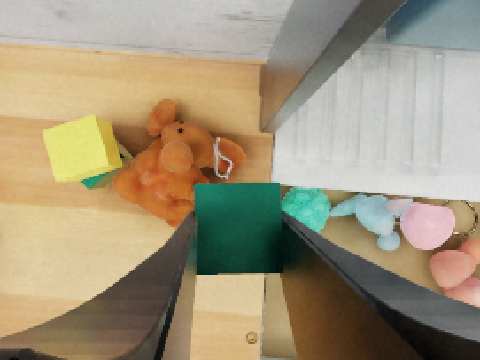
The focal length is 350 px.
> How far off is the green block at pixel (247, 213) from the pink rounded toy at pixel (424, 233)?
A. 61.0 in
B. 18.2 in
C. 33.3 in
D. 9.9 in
D
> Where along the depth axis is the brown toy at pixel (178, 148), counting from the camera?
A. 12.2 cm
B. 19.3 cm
B
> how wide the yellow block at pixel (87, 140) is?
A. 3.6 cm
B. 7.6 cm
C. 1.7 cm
A
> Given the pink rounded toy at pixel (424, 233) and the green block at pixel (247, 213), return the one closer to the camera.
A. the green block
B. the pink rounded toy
A
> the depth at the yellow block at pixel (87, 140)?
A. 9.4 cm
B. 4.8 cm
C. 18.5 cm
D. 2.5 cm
C
